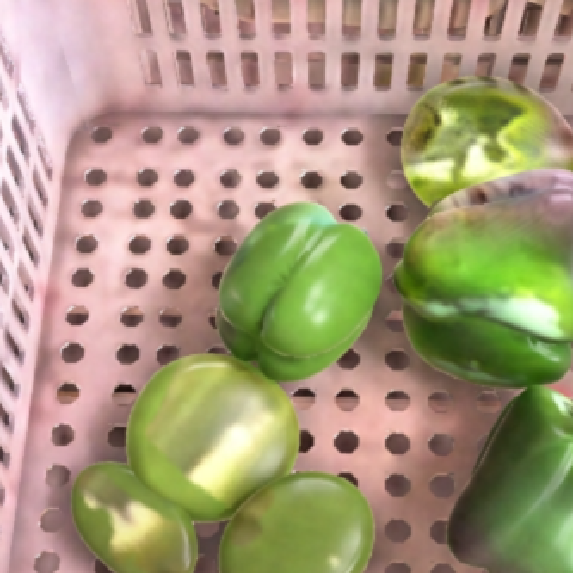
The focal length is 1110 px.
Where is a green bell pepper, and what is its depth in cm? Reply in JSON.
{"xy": [293, 305], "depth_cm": 45.7}
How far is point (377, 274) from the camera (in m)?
0.48
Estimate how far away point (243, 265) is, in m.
0.47
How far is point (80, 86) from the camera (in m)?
0.55
